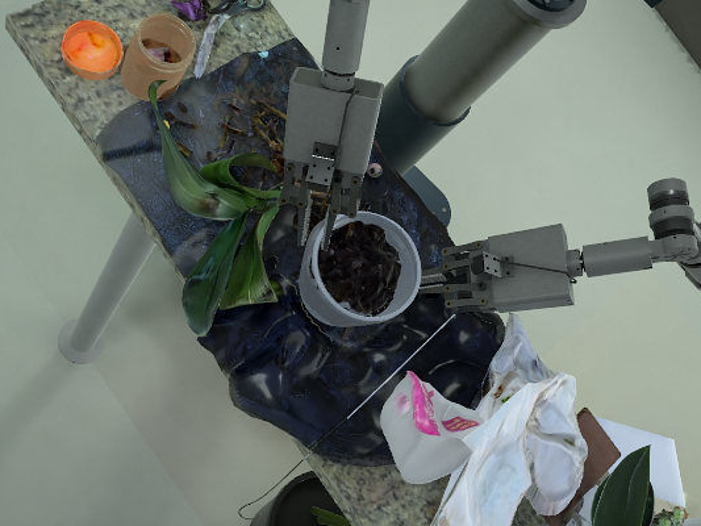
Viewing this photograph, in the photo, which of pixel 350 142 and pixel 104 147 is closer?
pixel 350 142

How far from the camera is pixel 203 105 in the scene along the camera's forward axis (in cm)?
125.1

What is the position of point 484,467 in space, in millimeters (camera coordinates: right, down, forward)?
(151, 230, 1047)

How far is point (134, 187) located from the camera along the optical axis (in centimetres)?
117.5

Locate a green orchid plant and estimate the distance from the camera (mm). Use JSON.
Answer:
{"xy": [213, 270], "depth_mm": 1120}

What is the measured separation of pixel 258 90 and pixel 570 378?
1.875 feet

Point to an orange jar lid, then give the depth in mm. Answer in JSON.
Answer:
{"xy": [86, 53], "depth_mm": 1207}

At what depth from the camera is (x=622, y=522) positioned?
41.39 inches

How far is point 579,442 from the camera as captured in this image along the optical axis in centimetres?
118.9

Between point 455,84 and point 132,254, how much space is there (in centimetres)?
63.1

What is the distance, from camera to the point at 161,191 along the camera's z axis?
1187 mm

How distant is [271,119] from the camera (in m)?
1.274

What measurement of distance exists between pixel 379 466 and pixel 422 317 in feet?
0.713

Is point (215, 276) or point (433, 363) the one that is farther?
point (433, 363)

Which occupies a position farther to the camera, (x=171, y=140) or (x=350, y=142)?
(x=171, y=140)

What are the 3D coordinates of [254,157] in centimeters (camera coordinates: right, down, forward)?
(-12.3, -13.6, 118.8)

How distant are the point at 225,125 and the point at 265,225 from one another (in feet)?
0.540

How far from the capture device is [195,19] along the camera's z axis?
4.100ft

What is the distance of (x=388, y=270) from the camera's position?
116.1 cm
